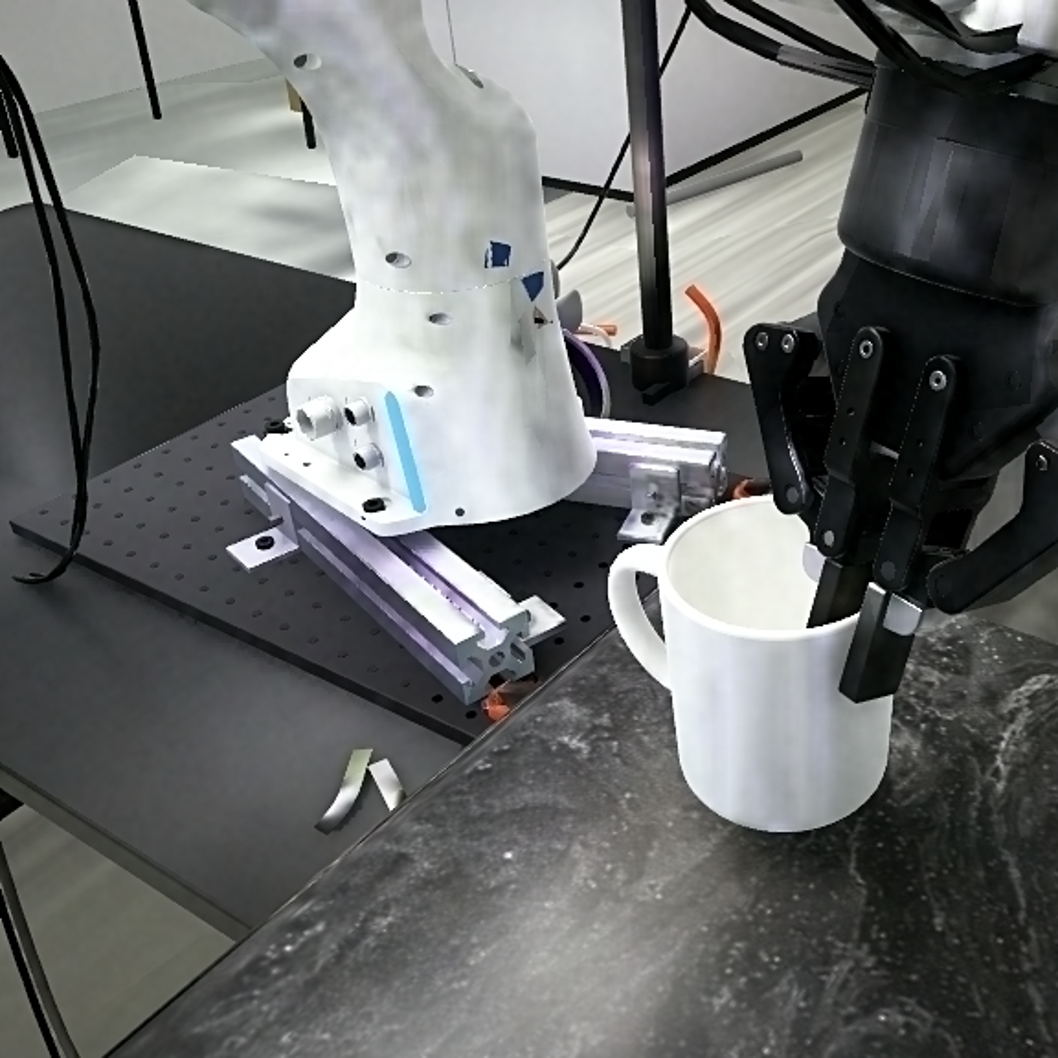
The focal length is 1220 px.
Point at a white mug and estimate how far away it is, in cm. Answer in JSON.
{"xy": [772, 731], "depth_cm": 37.4}
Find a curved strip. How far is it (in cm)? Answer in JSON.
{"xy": [340, 803], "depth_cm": 62.0}
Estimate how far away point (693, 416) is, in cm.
97.6
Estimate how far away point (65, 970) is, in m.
1.433
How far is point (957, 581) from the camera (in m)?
0.323
